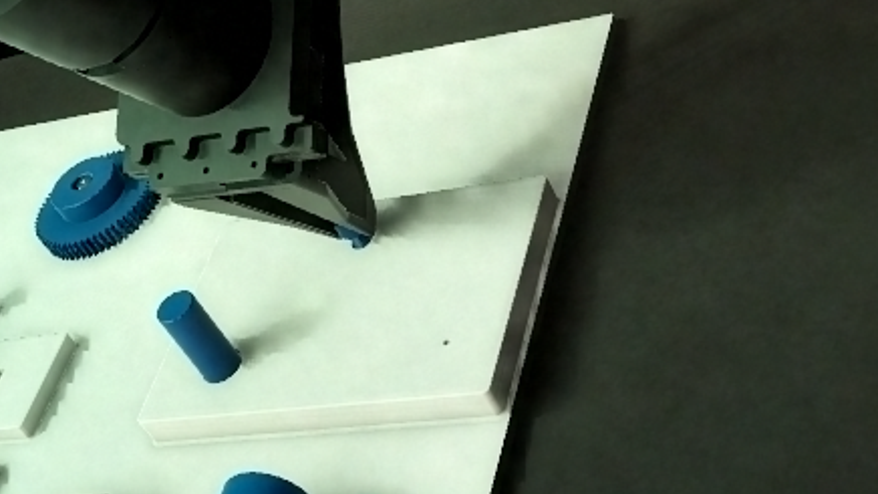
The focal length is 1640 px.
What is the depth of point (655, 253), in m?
0.599
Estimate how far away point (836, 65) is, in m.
0.631
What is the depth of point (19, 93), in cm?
89.6
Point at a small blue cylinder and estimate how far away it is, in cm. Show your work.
Position in the image: (186, 317)
Endpoints: (167, 296), (229, 377)
Span in pixels = sqrt((229 - 167)^2 + (377 - 296)^2) = 102 px
Actual span: about 3.9 cm
Distance = focal length * actual span / span in pixels = 1640 * 3.9 / 102 = 62.7 cm
